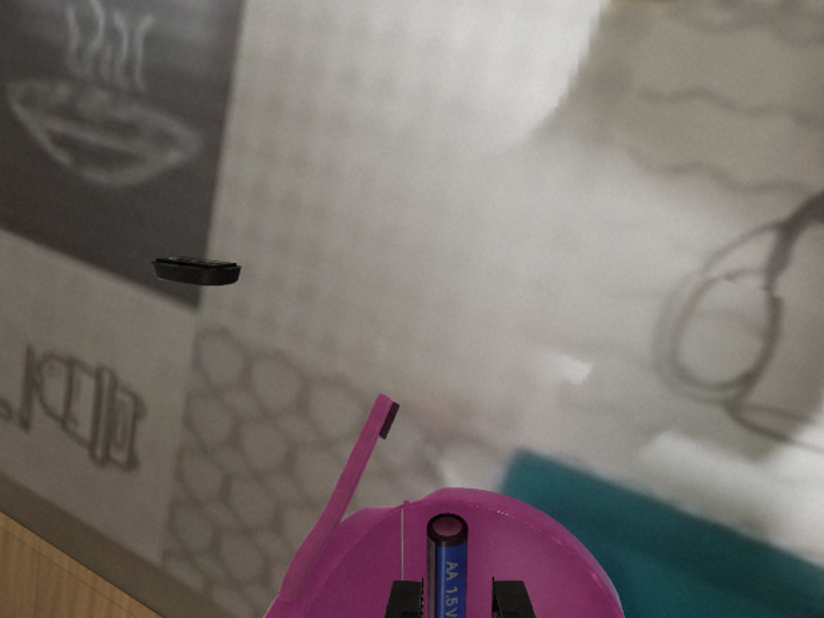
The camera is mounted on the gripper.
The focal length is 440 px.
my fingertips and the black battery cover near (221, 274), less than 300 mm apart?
Yes.
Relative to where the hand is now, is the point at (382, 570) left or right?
left
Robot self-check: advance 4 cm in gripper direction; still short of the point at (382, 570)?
No.
